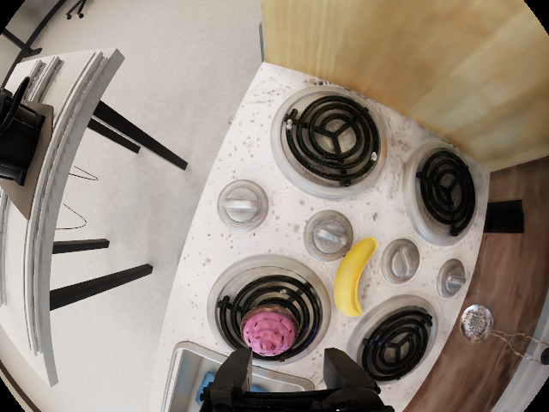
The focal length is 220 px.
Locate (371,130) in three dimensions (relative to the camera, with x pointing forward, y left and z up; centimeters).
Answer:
(22.0, -10.7, 8.4)

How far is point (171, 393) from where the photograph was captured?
0.211m

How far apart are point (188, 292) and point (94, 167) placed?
1.070 m

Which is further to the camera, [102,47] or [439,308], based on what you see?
[102,47]

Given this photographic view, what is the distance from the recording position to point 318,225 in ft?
0.715

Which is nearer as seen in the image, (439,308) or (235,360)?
(235,360)

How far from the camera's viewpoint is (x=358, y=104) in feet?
0.724

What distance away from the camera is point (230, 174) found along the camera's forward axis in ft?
0.767

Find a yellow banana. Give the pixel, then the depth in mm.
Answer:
(348, 265), 202 mm

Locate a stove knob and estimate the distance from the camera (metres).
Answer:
[400,261], 0.214 metres

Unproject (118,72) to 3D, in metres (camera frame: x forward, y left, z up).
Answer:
(0.903, 0.901, 0.772)

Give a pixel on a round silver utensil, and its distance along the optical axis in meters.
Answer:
(461, 326), 0.188 meters

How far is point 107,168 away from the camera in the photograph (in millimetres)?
856

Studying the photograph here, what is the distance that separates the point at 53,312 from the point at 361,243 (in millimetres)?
1729

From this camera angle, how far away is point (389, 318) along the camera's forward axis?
204 millimetres

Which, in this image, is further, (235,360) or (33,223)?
(33,223)

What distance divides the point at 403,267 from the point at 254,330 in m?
0.169

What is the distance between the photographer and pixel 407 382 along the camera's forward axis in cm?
21.0

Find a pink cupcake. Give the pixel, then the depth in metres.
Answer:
(275, 335), 0.155 metres

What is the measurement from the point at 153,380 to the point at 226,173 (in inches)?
12.01

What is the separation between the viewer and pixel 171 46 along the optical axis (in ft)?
2.981
